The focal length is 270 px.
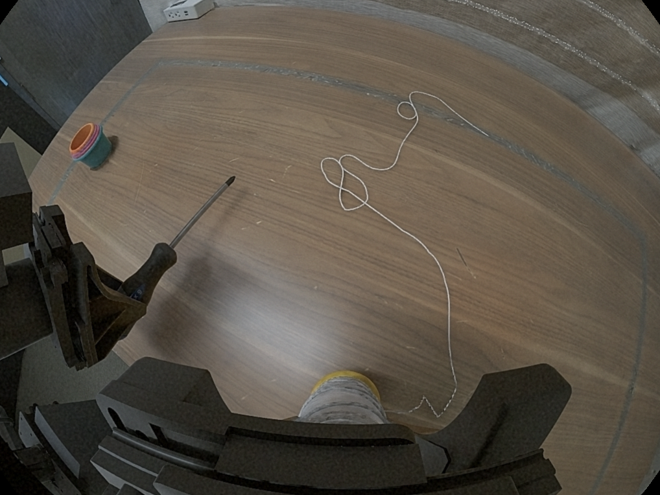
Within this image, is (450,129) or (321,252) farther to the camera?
(450,129)

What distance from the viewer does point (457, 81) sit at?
0.358 meters

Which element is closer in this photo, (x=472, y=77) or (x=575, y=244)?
(x=575, y=244)

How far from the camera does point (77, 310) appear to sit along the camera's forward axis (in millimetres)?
129

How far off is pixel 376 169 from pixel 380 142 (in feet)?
0.140

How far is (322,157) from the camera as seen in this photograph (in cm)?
31.1

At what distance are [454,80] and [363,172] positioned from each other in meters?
0.255

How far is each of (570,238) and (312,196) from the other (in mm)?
344

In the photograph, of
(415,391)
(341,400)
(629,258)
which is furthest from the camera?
(629,258)

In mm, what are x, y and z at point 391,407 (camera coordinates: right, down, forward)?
(59, 152, 225)

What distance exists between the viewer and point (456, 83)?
14.01 inches

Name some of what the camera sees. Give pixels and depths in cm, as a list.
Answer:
- orange stacking cup (83, 134): 30.5 cm
- white power outlet box (194, 8): 45.0 cm

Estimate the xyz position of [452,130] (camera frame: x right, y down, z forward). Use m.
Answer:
(0.165, -0.158, 0.322)

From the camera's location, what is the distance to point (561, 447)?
18.5cm

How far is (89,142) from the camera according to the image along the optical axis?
288 millimetres

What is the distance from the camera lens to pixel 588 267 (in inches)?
10.03

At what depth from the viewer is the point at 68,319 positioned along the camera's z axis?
0.440 feet

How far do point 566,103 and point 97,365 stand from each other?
2.112 m
